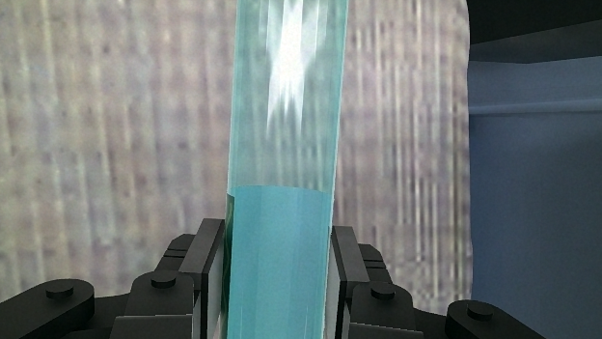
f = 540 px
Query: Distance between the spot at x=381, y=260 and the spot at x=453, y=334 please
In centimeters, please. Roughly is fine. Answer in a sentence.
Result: A straight line from the spot at x=381, y=260 to the spot at x=453, y=334 would be 4 centimeters long.
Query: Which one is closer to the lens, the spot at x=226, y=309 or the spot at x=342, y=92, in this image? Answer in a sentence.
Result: In this photo, of the spot at x=226, y=309 and the spot at x=342, y=92, the one closer to the camera is the spot at x=226, y=309.
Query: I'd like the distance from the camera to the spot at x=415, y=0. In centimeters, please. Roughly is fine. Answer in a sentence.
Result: Looking through the camera, the spot at x=415, y=0 is about 21 centimeters away.
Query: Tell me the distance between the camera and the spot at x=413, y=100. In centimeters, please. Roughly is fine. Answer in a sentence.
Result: The camera's distance to the spot at x=413, y=100 comes out to 22 centimeters.
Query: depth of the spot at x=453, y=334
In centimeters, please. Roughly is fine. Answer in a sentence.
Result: The picture puts the spot at x=453, y=334 at a depth of 10 centimeters.
